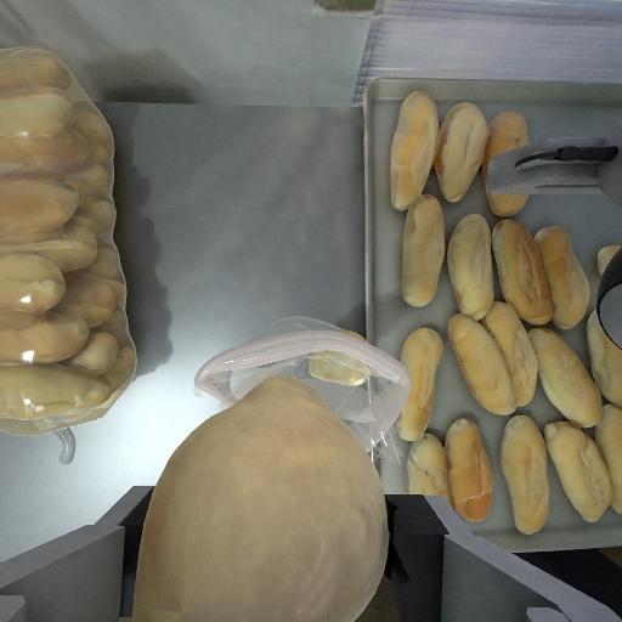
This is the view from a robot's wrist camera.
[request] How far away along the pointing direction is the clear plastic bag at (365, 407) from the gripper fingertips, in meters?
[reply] approximately 0.158 m
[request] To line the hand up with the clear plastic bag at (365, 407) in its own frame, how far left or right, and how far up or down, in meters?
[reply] right by 0.052 m; down by 0.018 m
